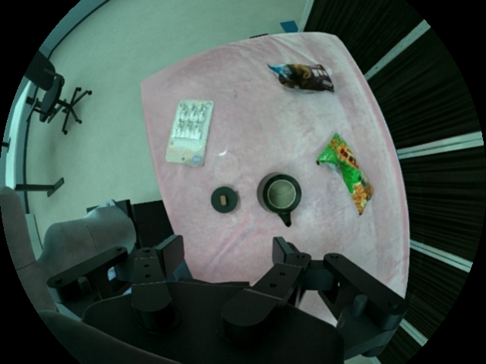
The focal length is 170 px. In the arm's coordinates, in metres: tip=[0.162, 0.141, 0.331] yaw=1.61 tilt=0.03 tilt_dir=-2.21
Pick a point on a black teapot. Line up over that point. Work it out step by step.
Black teapot: at (276, 185)
Going straight down, the gripper lands at: (239, 208)
Error right in the image ≈ 0.085 m
Error up in the image ≈ 0.053 m
Image right, in the arm's axes = (cos(yaw), sin(yaw)) = (cos(1.61), sin(1.61)) = (-0.039, 0.999)
Image up, in the arm's axes = (-sin(yaw), cos(yaw)) = (-0.999, -0.039)
Move = error right × image right + error up × image up = 0.085 × (-0.039, 0.999) + 0.053 × (-0.999, -0.039) = (-0.056, 0.083) m
New position = tip + move = (0.162, 0.141) + (-0.056, 0.083) = (0.106, 0.224) m
Length of the move = √((-0.056)² + 0.083²) = 0.100 m
Lined up to begin with (within 0.02 m)? 0.100 ≥ 0.02, so no
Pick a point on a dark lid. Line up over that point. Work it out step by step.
Dark lid: at (222, 201)
Going straight down, the gripper lands at: (239, 208)
Error right in the image ≈ -0.037 m
Error up in the image ≈ 0.017 m
Image right, in the arm's axes = (cos(yaw), sin(yaw)) = (cos(1.61), sin(1.61)) = (-0.039, 0.999)
Image up, in the arm's axes = (-sin(yaw), cos(yaw)) = (-0.999, -0.039)
Move = error right × image right + error up × image up = -0.037 × (-0.039, 0.999) + 0.017 × (-0.999, -0.039) = (-0.016, -0.038) m
New position = tip + move = (0.162, 0.141) + (-0.016, -0.038) = (0.146, 0.103) m
Length of the move = √((-0.016)² + (-0.038)²) = 0.041 m
Lined up to begin with (within 0.02 m)? 0.041 ≥ 0.02, so no
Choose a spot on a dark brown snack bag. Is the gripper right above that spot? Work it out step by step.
Dark brown snack bag: at (287, 72)
Going straight down, the gripper lands at: (239, 208)
Error right in the image ≈ 0.120 m
Error up in the image ≈ 0.339 m
Image right, in the arm's axes = (cos(yaw), sin(yaw)) = (cos(1.61), sin(1.61)) = (-0.039, 0.999)
Image up, in the arm's axes = (-sin(yaw), cos(yaw)) = (-0.999, -0.039)
Move = error right × image right + error up × image up = 0.120 × (-0.039, 0.999) + 0.339 × (-0.999, -0.039) = (-0.343, 0.107) m
New position = tip + move = (0.162, 0.141) + (-0.343, 0.107) = (-0.181, 0.248) m
Length of the move = √((-0.343)² + 0.107²) = 0.359 m
Lined up (within 0.02 m)? 0.359 ≥ 0.02, so no
